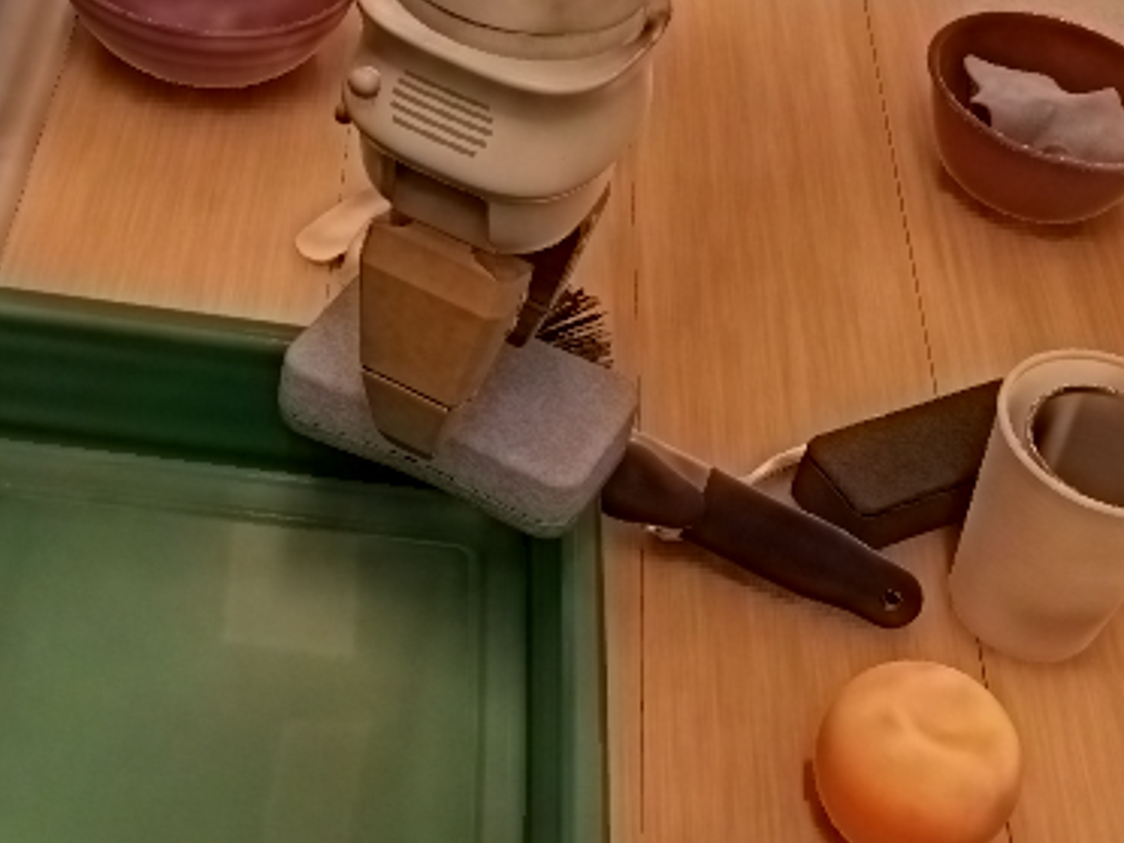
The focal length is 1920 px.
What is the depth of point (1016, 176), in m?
0.98
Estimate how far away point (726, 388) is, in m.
0.89
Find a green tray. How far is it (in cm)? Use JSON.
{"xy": [143, 732], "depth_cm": 69.6}
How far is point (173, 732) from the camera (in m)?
0.70
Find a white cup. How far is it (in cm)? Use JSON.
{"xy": [1059, 557], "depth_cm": 74.9}
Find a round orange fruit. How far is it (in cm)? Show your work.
Location: (953, 768)
Endpoints: (813, 765), (1024, 765)
Size in pixels = 1024 - 813 = 211 px
Actual size ~ 7.6 cm
Distance from the camera = focal length * actual size / size in pixels = 1920 * 7.6 / 211 = 69.2 cm
